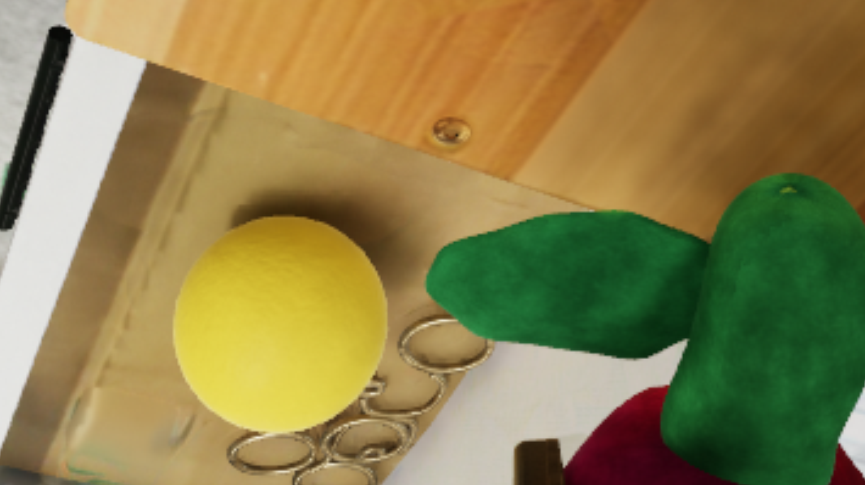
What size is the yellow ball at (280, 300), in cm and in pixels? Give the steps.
True span ≈ 6.1 cm
Opposite edges: (280, 217), (280, 433)
Apparent span = 433 - 217 = 216 px
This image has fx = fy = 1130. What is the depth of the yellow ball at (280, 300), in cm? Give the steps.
Depth = focal length × true span / apparent span = 1130 × 6.1 / 216 = 31.9 cm
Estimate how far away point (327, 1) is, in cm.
16.5
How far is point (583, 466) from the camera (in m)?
0.145
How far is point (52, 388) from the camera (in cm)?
40.9
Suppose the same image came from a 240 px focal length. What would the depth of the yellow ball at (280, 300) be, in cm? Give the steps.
Depth = focal length × true span / apparent span = 240 × 6.1 / 216 = 6.8 cm
